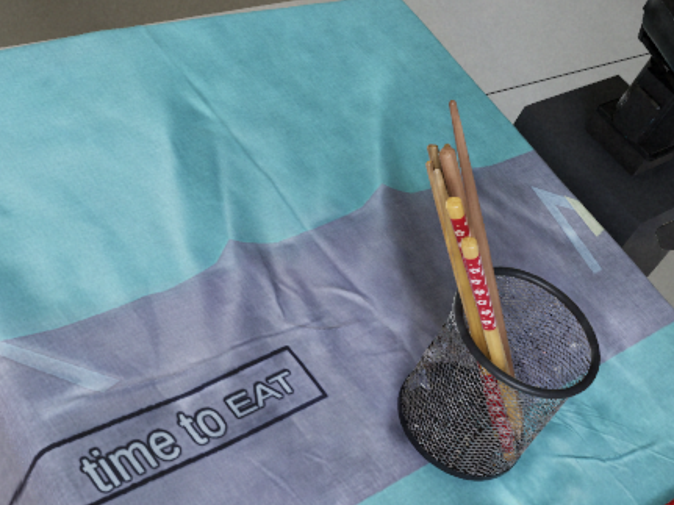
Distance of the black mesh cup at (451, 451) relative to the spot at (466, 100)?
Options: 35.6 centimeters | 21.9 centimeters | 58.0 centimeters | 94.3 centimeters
35.6 centimeters
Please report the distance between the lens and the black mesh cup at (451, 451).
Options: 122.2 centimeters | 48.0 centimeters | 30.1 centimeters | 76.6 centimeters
76.6 centimeters
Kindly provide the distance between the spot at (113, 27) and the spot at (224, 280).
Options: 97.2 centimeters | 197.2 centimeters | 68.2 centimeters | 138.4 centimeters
138.4 centimeters
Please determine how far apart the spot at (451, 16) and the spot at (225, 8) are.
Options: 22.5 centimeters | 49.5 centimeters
49.5 centimeters
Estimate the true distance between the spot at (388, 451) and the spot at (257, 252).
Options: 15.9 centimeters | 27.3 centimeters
15.9 centimeters
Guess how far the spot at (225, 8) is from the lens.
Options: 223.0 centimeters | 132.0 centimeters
223.0 centimeters
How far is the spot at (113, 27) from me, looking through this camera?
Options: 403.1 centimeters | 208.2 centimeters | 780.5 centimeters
208.2 centimeters
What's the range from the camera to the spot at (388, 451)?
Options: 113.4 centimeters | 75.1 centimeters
75.1 centimeters
